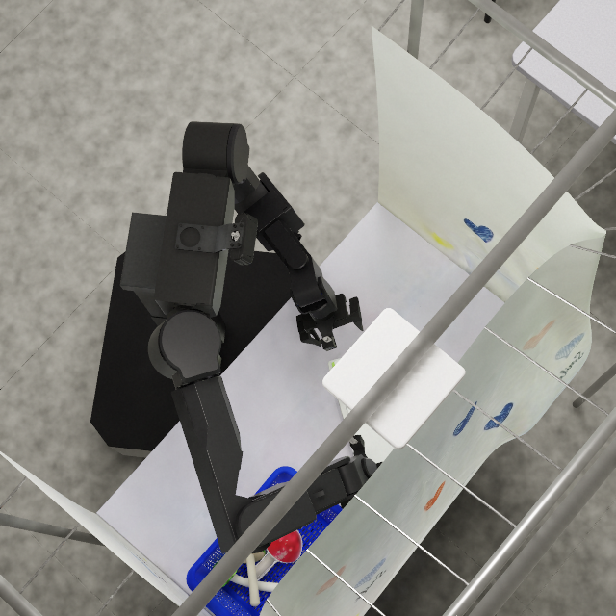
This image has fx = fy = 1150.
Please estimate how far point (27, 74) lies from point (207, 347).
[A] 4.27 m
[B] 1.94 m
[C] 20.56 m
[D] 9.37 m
[B]
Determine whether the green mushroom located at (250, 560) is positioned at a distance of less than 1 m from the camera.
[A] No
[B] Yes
[A]
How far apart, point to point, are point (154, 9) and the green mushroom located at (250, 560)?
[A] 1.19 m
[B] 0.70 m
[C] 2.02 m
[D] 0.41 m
[C]
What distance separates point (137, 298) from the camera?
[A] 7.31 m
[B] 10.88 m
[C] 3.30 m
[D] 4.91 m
[C]
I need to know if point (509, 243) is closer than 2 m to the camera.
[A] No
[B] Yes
[B]
